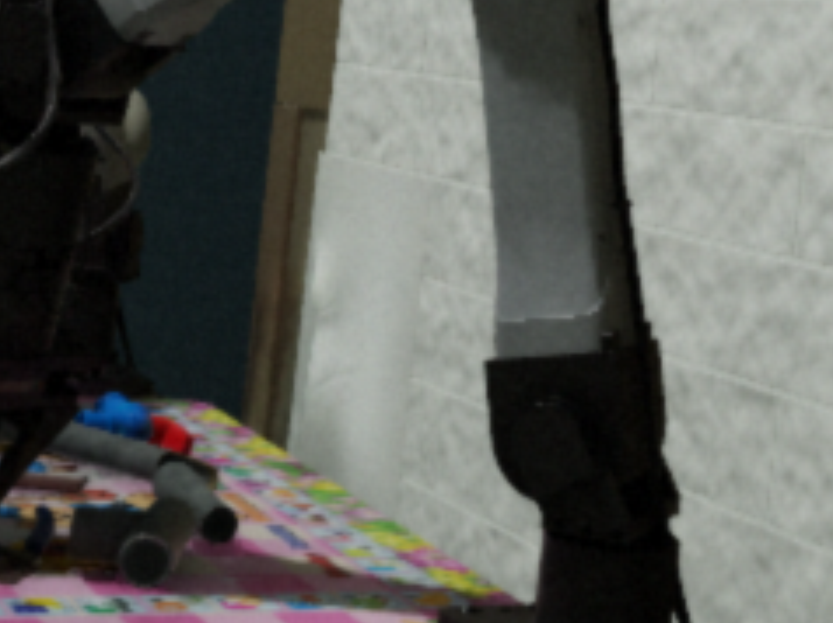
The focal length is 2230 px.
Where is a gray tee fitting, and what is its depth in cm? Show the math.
Position in the image: (124, 540)
Opposite edges: (66, 542), (189, 542)
Apparent size = 189 - 66 = 123 px
Actual size ≈ 6.1 cm
Depth = focal length · actual size / apparent size = 2230 · 6.1 / 123 = 110.6 cm
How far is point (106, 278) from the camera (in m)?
1.675
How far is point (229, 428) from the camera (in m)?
1.533
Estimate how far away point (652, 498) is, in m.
0.993
